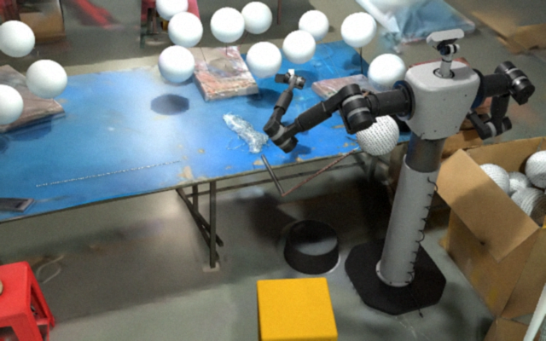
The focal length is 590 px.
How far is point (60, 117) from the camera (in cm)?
324.3
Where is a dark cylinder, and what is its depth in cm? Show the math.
Location: (318, 236)
Endpoints: (310, 219), (310, 274)
Apparent span = 274 − 219 = 55 px
True span ≈ 33.5 cm
Depth = focal length × true span ÷ apparent span = 590 × 33.5 ÷ 55 = 359.4 cm
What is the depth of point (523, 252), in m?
2.827
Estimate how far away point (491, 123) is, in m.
3.017
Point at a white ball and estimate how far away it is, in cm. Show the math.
Location: (263, 63)
Endpoints: (263, 41), (263, 78)
Apparent span = 78 − 41 = 37 px
True span ≈ 19.6 cm
Depth = focal length × true span ÷ apparent span = 590 × 19.6 ÷ 37 = 312.5 cm
